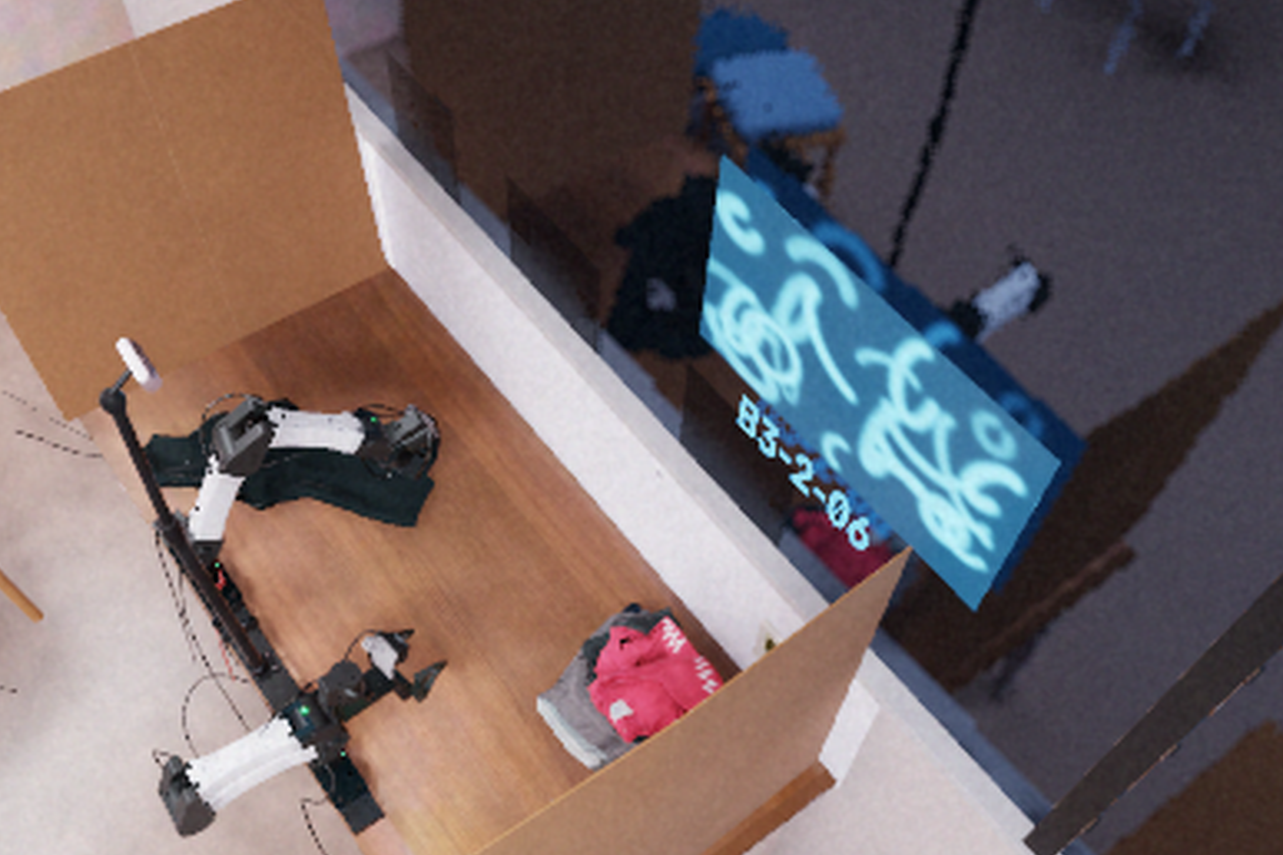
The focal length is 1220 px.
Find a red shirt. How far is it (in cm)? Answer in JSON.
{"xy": [638, 697], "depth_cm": 231.2}
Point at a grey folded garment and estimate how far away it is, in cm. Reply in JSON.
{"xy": [581, 734], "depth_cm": 232.6}
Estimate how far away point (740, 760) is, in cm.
193.0
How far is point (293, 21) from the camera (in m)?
2.335
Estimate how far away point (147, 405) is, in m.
2.718
